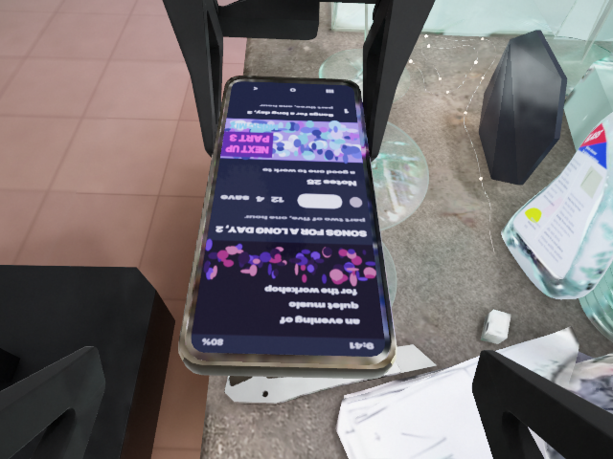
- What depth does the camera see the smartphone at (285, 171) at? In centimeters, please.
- Roughly 17.7 centimeters.
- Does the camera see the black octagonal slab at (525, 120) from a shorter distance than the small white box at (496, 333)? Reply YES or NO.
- NO.
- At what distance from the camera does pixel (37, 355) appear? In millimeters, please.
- Roughly 856 millimeters.
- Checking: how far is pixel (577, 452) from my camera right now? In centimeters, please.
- Roughly 7.3 centimeters.
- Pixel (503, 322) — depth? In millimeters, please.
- Roughly 363 millimeters.
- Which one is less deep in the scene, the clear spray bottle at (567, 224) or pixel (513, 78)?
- The clear spray bottle at (567, 224).
